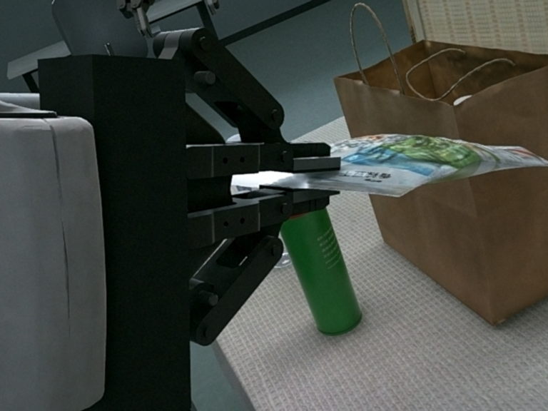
In this image, the depth of the snack packet @ [428, 163] is roughly thirty-two centimetres.
Of point [33, 306] and point [230, 324], the camera is farther from point [230, 324].
The distance of point [447, 188] from the snack packet @ [428, 163] is about forty-four centimetres.
Along the camera's viewing axis, point [412, 72] is ninety-three centimetres out.
